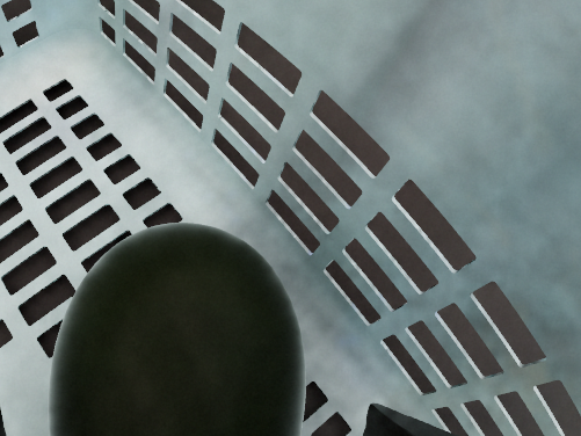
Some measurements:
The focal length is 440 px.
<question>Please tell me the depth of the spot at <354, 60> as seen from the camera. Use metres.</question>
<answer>0.095 m.</answer>
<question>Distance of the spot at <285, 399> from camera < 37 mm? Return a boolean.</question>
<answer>false</answer>
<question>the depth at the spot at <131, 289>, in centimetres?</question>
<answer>Close to 8.0 cm.</answer>
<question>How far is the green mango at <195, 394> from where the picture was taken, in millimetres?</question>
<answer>About 72 mm.</answer>
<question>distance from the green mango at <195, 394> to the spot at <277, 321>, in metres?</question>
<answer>approx 0.025 m</answer>
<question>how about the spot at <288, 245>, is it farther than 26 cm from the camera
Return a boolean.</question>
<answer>false</answer>
